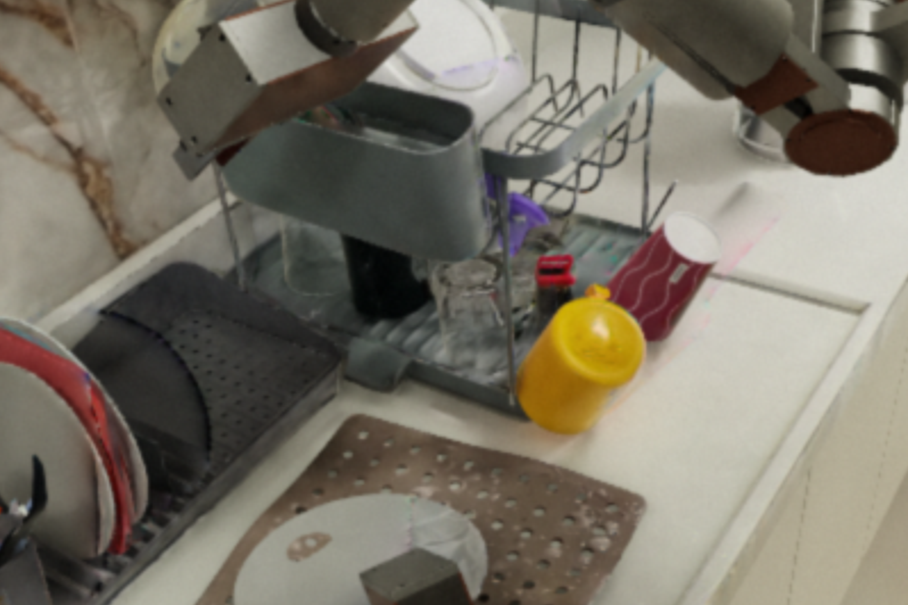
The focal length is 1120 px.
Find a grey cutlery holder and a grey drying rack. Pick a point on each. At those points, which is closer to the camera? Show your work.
Grey cutlery holder: pixel (417, 205), depth ≈ 86.6 cm
Grey drying rack: pixel (585, 239), depth ≈ 123.7 cm
Compare the depths: 86.6 < 123.7
Closer: grey cutlery holder
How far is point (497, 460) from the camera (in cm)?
100.0
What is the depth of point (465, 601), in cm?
65.3
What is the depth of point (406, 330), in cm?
114.1
